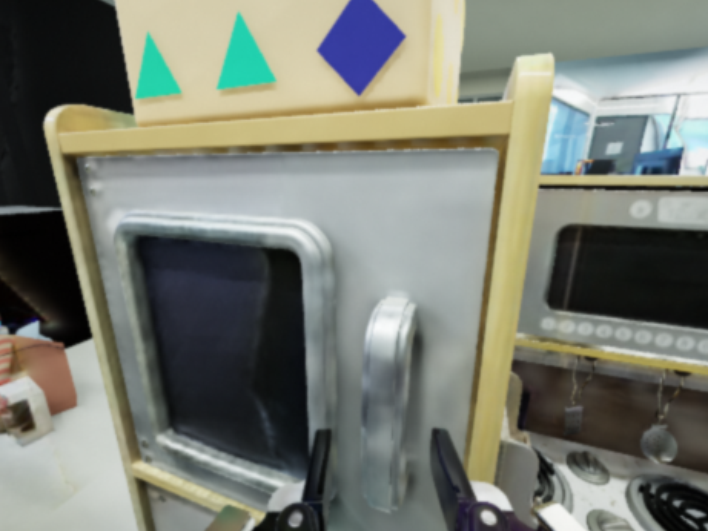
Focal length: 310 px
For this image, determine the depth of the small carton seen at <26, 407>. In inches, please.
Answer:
about 47.2 in
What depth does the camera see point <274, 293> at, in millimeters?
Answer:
about 170 mm
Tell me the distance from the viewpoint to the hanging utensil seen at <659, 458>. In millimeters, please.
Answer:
about 410 mm
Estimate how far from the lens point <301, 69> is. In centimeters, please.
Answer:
about 14.7 cm
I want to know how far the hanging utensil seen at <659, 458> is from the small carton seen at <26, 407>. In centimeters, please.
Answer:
about 184.5 cm
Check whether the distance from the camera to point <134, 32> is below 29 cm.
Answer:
yes
